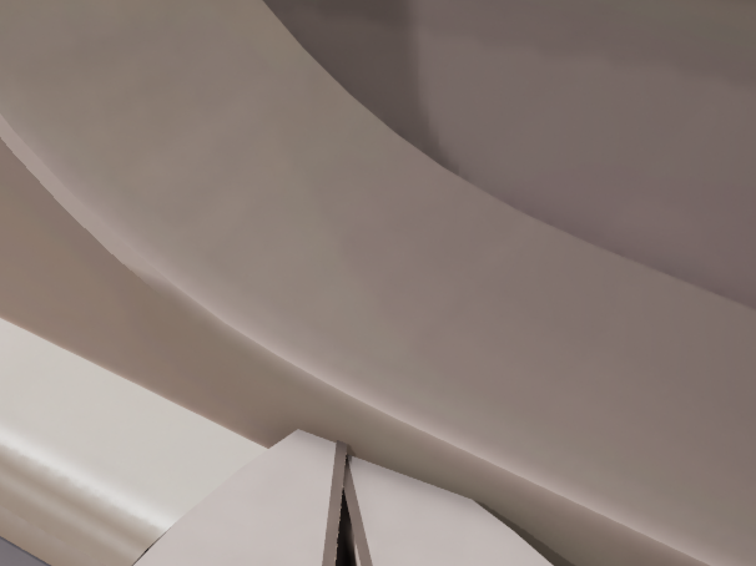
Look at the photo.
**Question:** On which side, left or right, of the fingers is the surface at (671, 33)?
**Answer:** The surface at (671, 33)? right.

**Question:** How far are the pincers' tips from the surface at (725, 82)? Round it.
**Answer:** About 7 cm.

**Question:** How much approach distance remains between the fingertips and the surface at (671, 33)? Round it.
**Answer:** About 6 cm, forward only.

